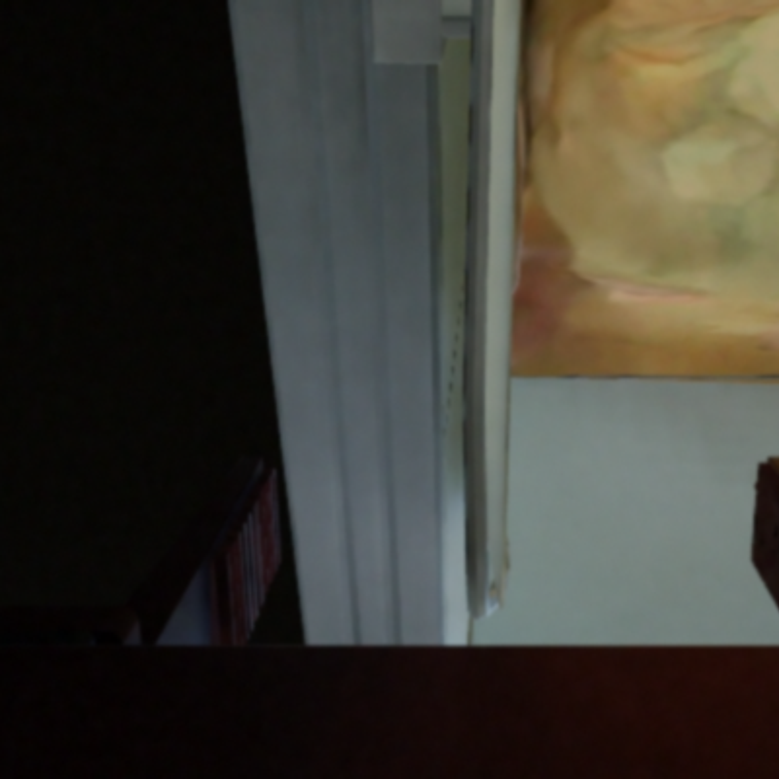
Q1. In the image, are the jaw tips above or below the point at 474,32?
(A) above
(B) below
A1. (B)

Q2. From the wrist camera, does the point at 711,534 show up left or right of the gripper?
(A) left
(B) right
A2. (B)

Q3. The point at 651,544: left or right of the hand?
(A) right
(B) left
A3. (A)

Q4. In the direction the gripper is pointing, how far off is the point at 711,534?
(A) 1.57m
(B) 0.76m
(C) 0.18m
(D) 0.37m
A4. (D)

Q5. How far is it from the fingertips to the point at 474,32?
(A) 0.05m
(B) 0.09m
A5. (B)

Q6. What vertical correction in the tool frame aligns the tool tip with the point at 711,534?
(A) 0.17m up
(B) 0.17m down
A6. (B)

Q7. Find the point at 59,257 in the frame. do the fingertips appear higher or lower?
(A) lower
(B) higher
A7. (A)

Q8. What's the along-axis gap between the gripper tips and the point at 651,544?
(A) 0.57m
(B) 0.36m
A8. (B)

